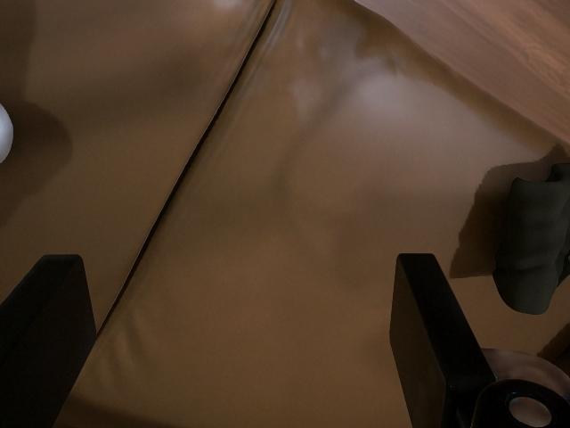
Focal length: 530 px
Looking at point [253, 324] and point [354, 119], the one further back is point [253, 324].
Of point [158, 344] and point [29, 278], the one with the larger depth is point [158, 344].
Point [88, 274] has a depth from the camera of forty-eight centimetres.
